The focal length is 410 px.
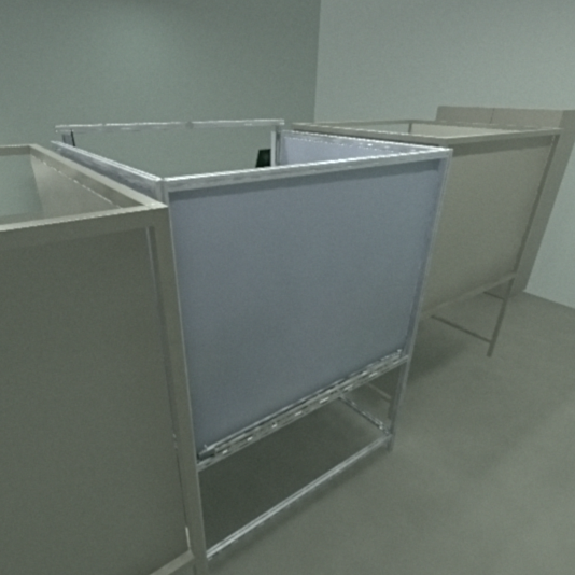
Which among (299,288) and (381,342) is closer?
(299,288)

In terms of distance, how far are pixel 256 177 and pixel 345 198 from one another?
1.307 feet

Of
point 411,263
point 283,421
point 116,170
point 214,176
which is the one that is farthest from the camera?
point 411,263

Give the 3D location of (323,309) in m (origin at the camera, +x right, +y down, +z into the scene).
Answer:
(0.141, 0.087, 1.626)

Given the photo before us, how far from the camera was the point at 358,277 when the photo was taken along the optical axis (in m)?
1.693

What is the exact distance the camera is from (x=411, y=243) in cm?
185.3

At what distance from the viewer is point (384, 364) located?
80.10 inches

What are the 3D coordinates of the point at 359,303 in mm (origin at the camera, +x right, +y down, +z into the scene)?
(302, 66, 1761)

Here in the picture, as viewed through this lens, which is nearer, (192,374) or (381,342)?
(192,374)

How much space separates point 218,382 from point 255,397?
0.214 meters

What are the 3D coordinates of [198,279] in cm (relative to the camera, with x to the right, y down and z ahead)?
(-26.1, -2.4, 120.9)

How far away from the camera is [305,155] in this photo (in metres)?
2.384

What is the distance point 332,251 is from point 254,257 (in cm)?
35.1

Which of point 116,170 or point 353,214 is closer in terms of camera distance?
point 116,170

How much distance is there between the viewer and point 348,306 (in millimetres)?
1721

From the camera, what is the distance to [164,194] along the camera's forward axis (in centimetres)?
104.8

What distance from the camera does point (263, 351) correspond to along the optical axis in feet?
4.890

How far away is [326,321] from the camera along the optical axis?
166.5 cm

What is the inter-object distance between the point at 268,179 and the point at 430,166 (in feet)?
2.708

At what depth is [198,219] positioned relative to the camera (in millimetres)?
1143

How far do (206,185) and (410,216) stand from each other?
98.7 cm

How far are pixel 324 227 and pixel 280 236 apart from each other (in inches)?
7.74

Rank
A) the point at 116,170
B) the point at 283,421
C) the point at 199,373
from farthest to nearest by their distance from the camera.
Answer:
the point at 283,421 > the point at 199,373 > the point at 116,170
